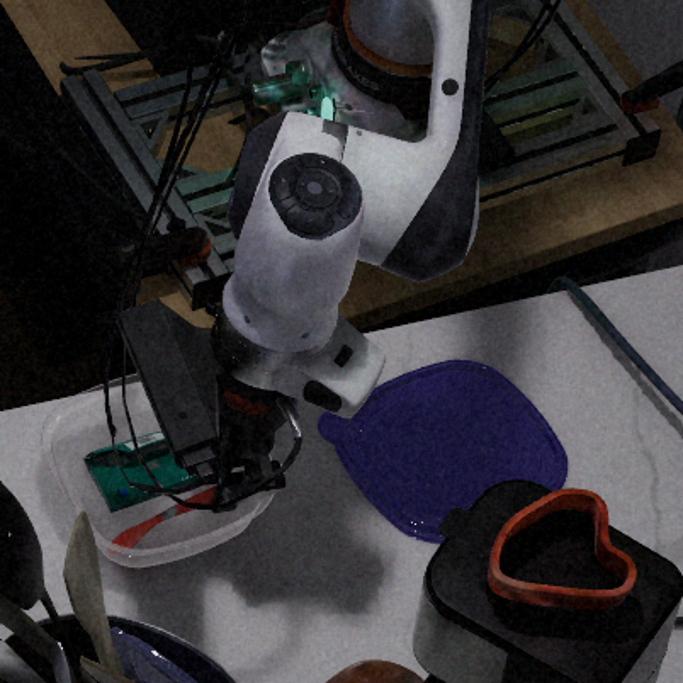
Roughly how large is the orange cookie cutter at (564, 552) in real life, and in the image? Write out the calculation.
True span: about 10.0 cm
Opposite edges: (492, 546), (630, 558)
Apparent span = sqrt((630 - 492)^2 + (558 - 546)^2) = 139 px
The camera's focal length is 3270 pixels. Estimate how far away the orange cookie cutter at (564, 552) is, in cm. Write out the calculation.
Depth = focal length * true span / apparent span = 3270 * 10.0 / 139 = 235.3 cm
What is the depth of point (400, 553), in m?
2.673
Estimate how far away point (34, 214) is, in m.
3.717
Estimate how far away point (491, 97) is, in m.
3.208
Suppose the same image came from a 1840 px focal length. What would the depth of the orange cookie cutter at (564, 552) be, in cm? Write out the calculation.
Depth = focal length * true span / apparent span = 1840 * 10.0 / 139 = 132.4 cm
